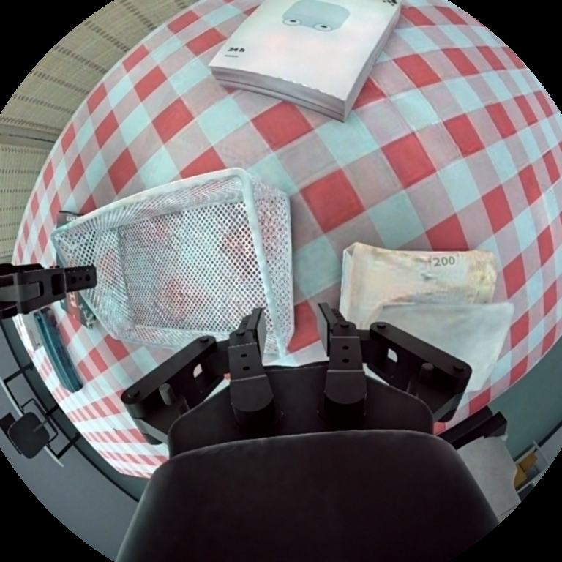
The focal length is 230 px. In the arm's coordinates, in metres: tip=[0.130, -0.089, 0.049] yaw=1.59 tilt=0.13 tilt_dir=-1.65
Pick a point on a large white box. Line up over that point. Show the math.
Large white box: at (318, 76)
Going straight down, the gripper lands at: (295, 301)
Gap right in the image ≈ 0.035 m
Gap up in the image ≈ 0.179 m
Image right, in the arm's axes = (cos(yaw), sin(yaw)) = (cos(1.59), sin(1.59)) = (-0.019, 1.000)
Image up, in the arm's axes = (-sin(yaw), cos(yaw)) = (-1.000, -0.019)
Move = gap right × image right + gap up × image up = 0.035 × (-0.019, 1.000) + 0.179 × (-1.000, -0.019) = (-0.180, 0.032) m
New position = tip + move = (0.130, -0.089) + (-0.180, 0.032) = (-0.050, -0.057) m
Distance to move = √((-0.180)² + 0.032²) = 0.183 m
Lined up to begin with (within 0.02 m)? 0.183 ≥ 0.02, so no
